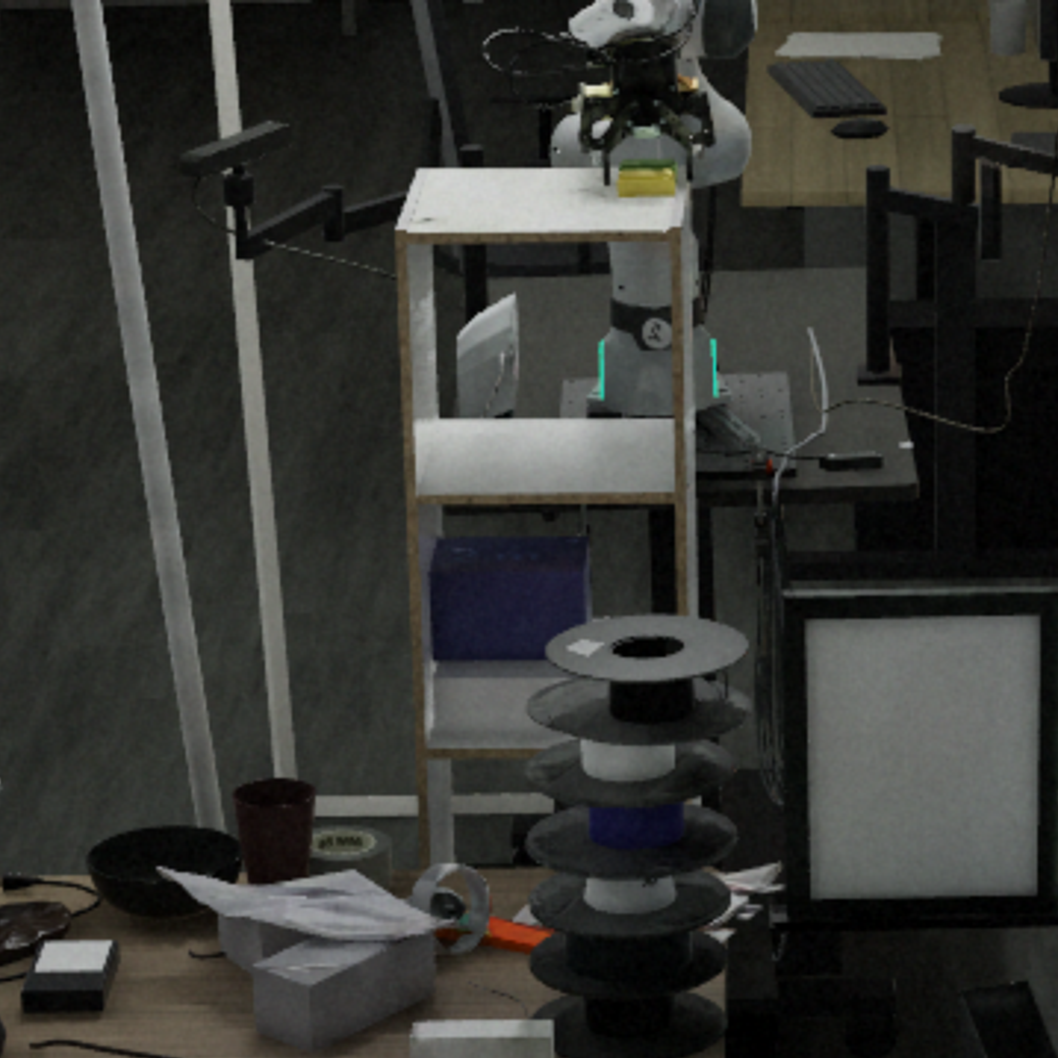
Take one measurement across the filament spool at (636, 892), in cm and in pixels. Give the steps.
Physical span ≈ 20.0 cm
Edge pixels: (535, 887), (730, 898)
Apparent span = √((730 - 535)² + (898 - 887)²) = 195 px
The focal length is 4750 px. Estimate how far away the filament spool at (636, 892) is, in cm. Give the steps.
Distance = focal length × physical span / apparent span = 4750 × 20.0 / 195 = 487.2 cm
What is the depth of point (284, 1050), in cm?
475.3
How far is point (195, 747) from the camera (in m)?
5.888
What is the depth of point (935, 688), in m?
4.476
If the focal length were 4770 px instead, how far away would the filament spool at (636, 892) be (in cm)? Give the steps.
Distance = focal length × physical span / apparent span = 4770 × 20.0 / 195 = 489.2 cm
